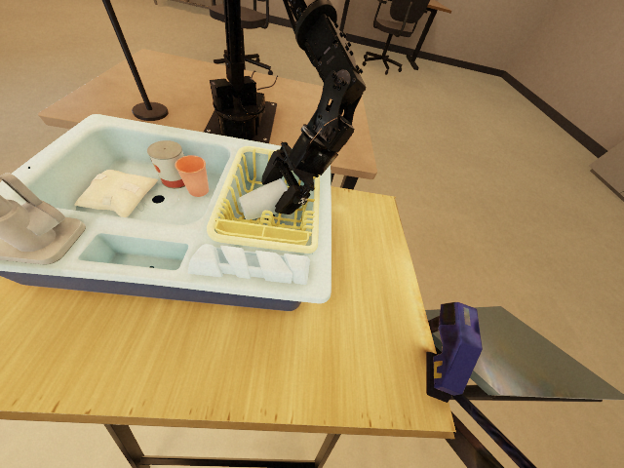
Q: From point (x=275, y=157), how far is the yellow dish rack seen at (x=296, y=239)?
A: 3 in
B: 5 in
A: B: 5 in
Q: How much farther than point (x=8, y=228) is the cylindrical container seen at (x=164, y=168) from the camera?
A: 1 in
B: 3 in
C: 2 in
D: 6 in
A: D: 6 in
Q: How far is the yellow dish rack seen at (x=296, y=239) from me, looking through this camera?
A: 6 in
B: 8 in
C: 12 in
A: C: 12 in
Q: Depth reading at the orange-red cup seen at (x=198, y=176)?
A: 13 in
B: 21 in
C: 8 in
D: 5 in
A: A: 13 in
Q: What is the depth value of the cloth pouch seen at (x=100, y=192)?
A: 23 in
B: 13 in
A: B: 13 in
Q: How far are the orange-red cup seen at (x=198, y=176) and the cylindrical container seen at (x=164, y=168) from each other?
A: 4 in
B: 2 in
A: B: 2 in
